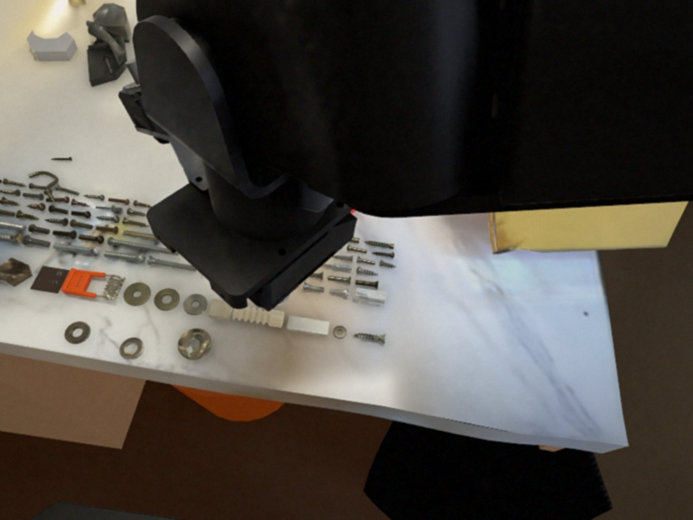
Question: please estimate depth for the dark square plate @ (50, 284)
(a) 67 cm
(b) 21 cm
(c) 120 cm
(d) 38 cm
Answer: (d)

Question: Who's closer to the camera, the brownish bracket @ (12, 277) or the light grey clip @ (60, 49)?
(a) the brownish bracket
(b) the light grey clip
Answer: (a)

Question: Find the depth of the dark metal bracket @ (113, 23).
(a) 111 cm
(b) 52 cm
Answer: (b)

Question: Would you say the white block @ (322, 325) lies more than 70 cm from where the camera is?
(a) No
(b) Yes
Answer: (a)

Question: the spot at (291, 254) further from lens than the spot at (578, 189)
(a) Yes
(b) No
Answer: (a)

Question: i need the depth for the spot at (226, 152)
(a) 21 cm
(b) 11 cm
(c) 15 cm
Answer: (c)

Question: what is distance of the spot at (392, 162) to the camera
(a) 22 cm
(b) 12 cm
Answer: (b)

